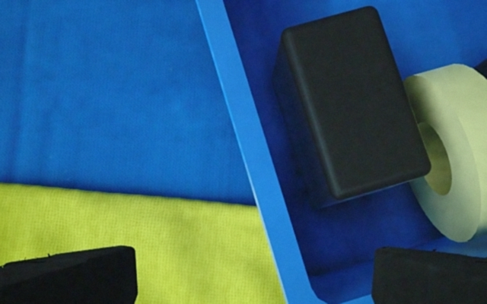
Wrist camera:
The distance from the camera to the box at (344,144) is 19 centimetres.
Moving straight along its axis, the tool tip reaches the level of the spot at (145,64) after 24 centimetres.
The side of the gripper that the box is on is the right.
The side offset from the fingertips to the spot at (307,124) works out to 2 centimetres right.
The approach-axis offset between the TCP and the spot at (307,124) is 10 centimetres.
